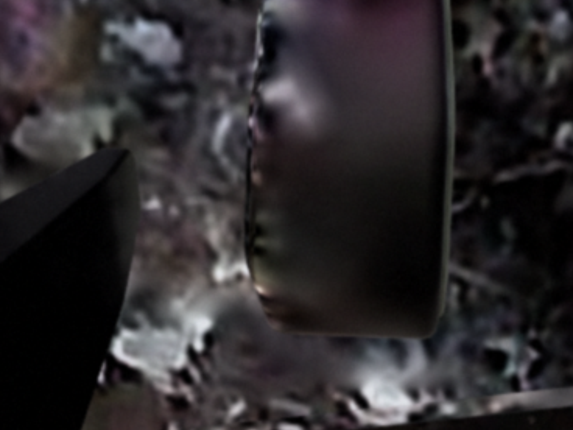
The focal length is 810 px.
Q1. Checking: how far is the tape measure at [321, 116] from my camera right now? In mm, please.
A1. 116 mm

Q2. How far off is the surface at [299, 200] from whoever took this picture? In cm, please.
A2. 11.9 cm

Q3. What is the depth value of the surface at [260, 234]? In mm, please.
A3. 121 mm

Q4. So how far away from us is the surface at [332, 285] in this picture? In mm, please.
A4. 124 mm

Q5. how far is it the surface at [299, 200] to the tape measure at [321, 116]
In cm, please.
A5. 1.3 cm

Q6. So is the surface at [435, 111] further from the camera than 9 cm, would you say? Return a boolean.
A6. True

